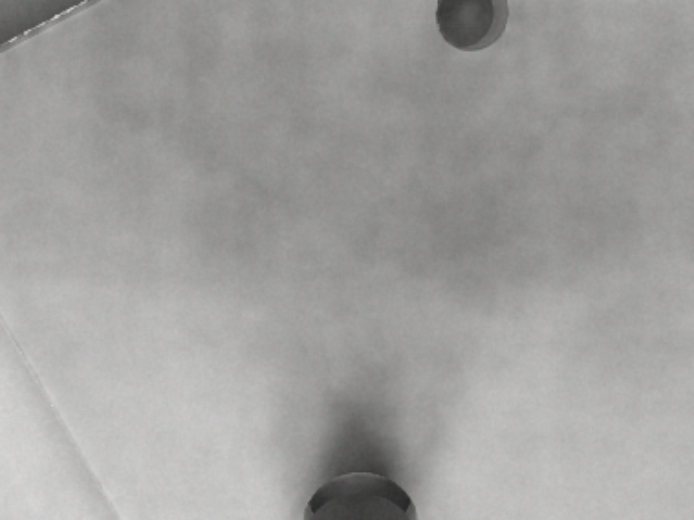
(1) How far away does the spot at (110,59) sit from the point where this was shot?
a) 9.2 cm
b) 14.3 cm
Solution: b) 14.3 cm
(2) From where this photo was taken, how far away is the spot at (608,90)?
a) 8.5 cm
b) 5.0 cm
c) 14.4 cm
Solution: c) 14.4 cm
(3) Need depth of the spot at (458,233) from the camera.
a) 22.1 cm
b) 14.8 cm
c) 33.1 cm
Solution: b) 14.8 cm
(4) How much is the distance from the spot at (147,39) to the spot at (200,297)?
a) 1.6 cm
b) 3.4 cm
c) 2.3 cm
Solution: b) 3.4 cm
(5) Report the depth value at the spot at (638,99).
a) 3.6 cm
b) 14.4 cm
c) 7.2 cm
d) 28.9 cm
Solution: b) 14.4 cm
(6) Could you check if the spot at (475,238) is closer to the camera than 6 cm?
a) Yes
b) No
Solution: b) No
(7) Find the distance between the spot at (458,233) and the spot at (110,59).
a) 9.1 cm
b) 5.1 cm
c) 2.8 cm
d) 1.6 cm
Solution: b) 5.1 cm
